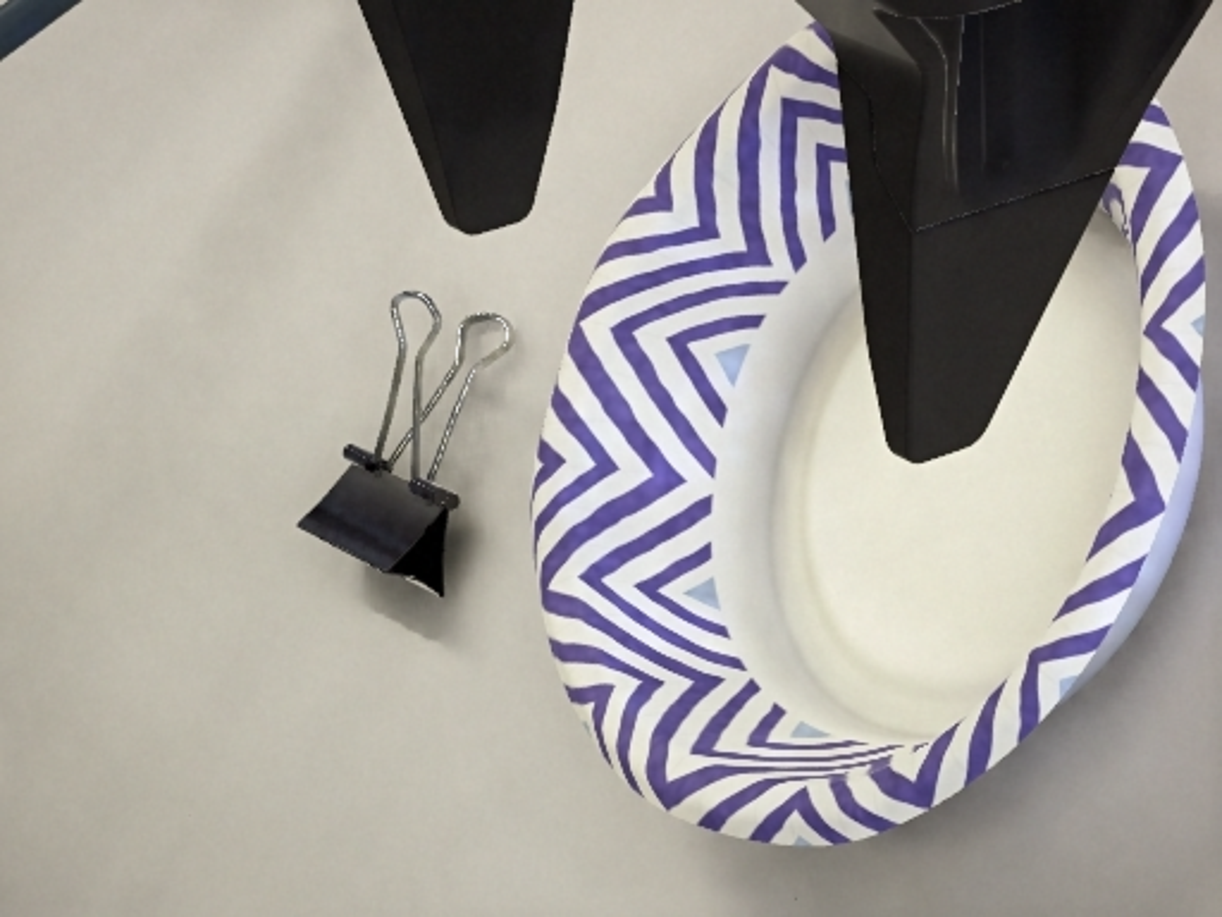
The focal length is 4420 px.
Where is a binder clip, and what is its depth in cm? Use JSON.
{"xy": [399, 512], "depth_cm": 86.6}
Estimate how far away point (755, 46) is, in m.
0.843
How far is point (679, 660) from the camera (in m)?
0.776
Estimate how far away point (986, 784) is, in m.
0.750
